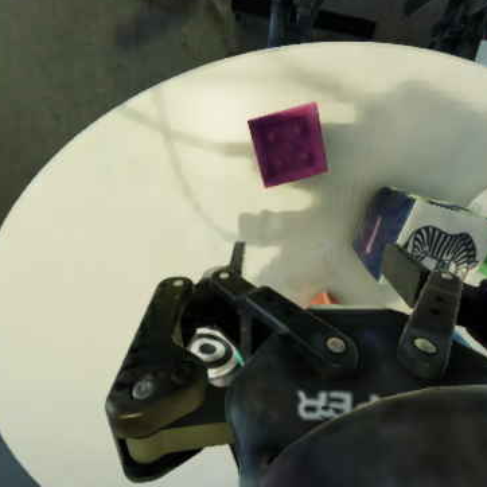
The width across the magenta building block at 279,152 works out to 0.054 metres.
As far as I can tell, the magenta building block at 279,152 is 0.209 metres from the camera.
